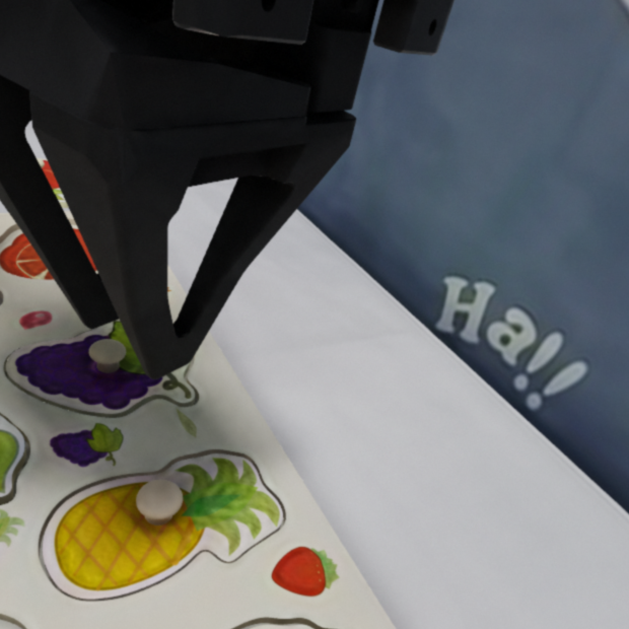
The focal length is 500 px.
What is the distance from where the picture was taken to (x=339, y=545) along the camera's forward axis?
5.78 inches

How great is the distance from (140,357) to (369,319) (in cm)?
16.8

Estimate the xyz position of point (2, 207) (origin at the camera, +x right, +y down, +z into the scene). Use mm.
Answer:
(-179, -60, 280)

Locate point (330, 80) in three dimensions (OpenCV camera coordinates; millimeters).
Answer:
(3, -46, 105)

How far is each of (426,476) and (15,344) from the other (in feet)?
0.546

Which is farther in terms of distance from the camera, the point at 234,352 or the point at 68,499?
the point at 234,352

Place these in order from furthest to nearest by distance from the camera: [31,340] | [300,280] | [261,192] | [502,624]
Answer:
[300,280] → [31,340] → [502,624] → [261,192]

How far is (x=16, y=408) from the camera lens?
159mm

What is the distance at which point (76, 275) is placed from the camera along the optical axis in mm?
134

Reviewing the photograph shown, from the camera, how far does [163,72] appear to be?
7.2cm

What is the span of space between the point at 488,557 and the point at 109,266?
15.3 cm

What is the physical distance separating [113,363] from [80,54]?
0.132m

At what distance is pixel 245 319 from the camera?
247 mm

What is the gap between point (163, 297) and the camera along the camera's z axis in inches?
4.42

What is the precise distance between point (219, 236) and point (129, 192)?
52 millimetres

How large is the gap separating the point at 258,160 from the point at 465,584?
0.464 ft

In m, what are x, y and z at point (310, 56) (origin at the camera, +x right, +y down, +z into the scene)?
(-0.001, -0.049, 0.101)

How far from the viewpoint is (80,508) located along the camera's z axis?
13.5 centimetres

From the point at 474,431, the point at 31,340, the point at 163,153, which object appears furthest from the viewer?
the point at 474,431

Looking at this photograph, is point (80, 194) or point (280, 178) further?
point (280, 178)

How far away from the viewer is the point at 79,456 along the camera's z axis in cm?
15.0

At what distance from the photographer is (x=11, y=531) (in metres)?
0.125

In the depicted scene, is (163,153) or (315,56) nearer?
(163,153)
